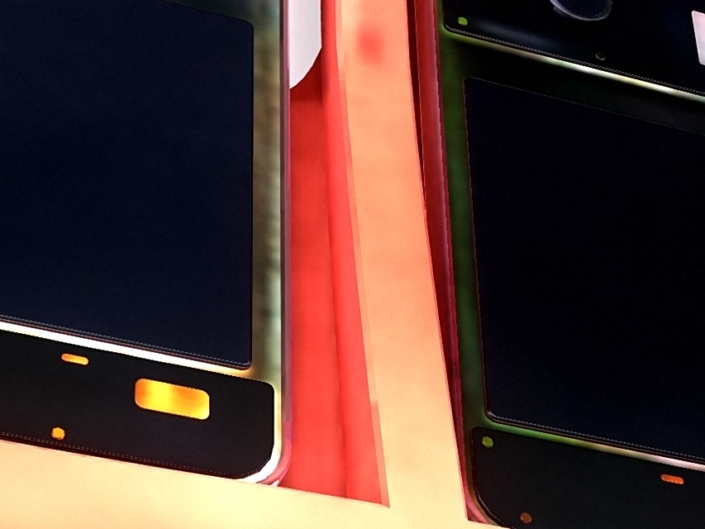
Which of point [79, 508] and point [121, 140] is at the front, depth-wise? Point [79, 508]
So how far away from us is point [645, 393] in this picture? About 397 millimetres
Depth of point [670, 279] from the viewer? About 416 millimetres
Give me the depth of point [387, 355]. About 373 millimetres
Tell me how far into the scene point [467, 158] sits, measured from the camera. About 417 millimetres
